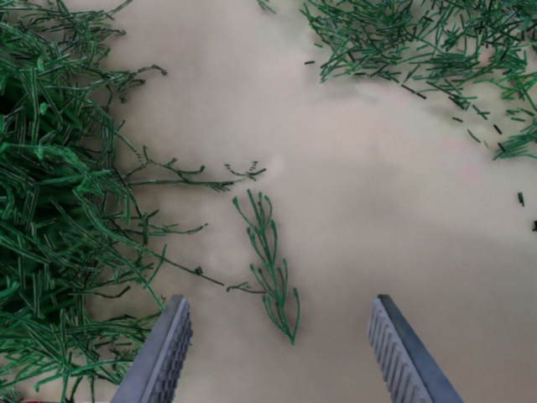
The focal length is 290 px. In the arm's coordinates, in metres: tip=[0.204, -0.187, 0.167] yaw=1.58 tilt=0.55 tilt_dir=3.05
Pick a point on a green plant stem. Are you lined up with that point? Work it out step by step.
Green plant stem: at (262, 232)
Spot straight below the gripper: (269, 281)
Error right in the image ≈ -0.006 m
Error up in the image ≈ 0.037 m
Image right, in the arm's axes = (cos(yaw), sin(yaw)) = (cos(1.58), sin(1.58)) = (-0.009, 1.000)
Image up, in the arm's axes = (-sin(yaw), cos(yaw)) = (-1.000, -0.009)
Move = error right * image right + error up * image up = -0.006 * (-0.009, 1.000) + 0.037 * (-1.000, -0.009) = (-0.037, -0.006) m
Goal = tip + move = (0.204, -0.187) + (-0.037, -0.006) = (0.167, -0.193) m
Distance to move = sqrt((-0.037)^2 + (-0.006)^2) = 0.037 m
Lined up (within 0.02 m)? 0.037 >= 0.02, so no
